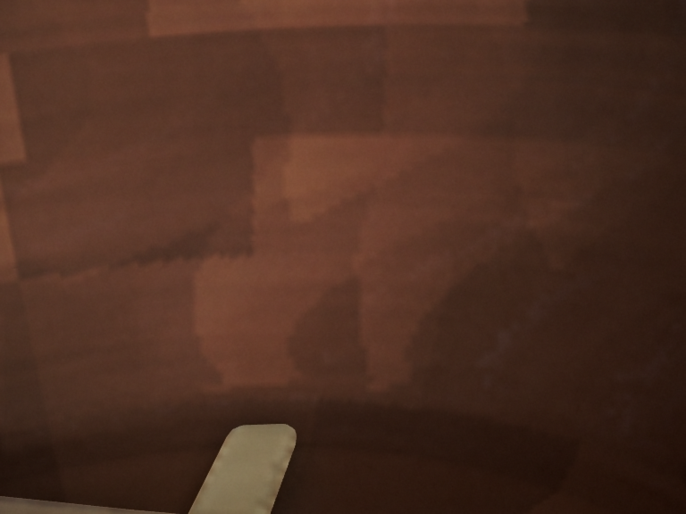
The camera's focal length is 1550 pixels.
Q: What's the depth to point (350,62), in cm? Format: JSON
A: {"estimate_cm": 25.3}
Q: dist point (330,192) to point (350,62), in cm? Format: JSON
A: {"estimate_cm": 2.2}
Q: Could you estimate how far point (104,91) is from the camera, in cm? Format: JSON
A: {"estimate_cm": 25.5}
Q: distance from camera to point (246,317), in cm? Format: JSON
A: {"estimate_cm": 24.5}
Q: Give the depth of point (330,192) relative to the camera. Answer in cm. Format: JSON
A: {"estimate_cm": 25.1}
